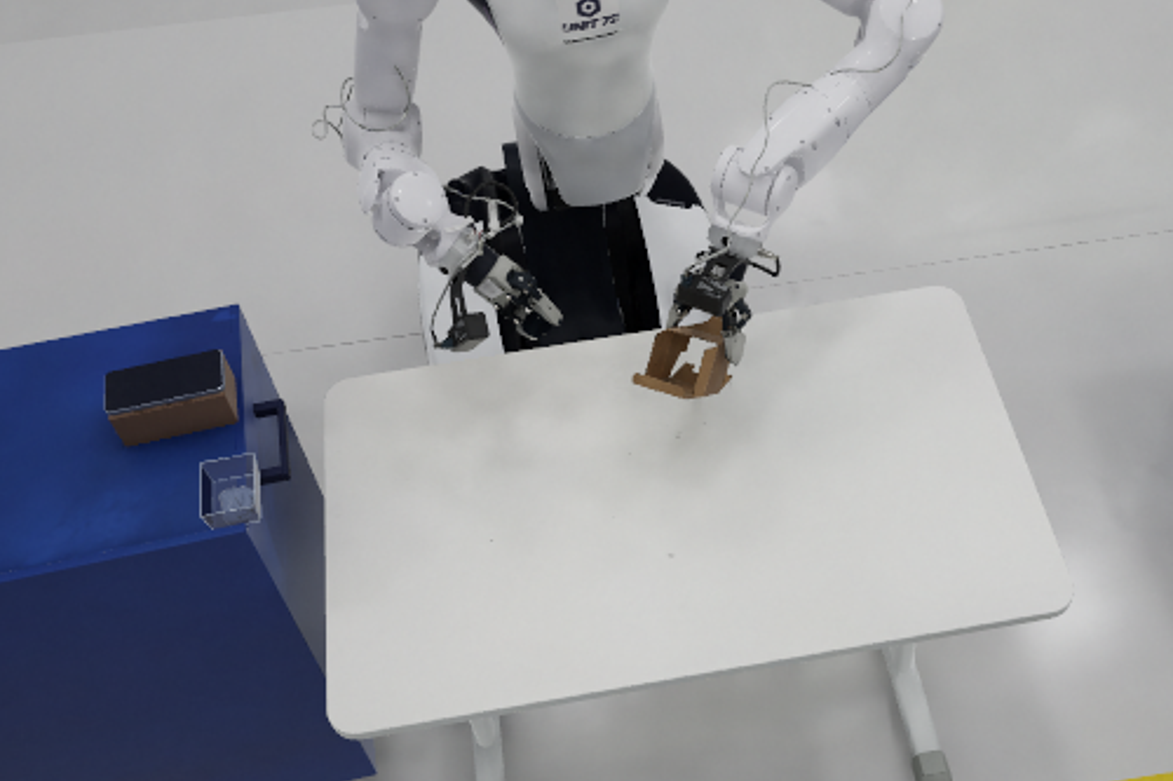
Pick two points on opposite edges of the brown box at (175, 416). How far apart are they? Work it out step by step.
Physical size ≈ 16.3 cm
Edge pixels: (124, 444), (234, 386)
Size in the image = √((234 - 124)² + (444 - 386)²) = 124 px
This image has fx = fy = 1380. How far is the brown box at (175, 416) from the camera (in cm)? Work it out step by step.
Depth = focal length × physical size / size in the image = 1380 × 16.3 / 124 = 181.4 cm
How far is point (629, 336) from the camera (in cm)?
214.6
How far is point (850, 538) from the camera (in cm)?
190.7
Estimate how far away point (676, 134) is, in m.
3.49
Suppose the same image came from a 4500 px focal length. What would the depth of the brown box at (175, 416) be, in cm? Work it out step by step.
Depth = focal length × physical size / size in the image = 4500 × 16.3 / 124 = 591.5 cm
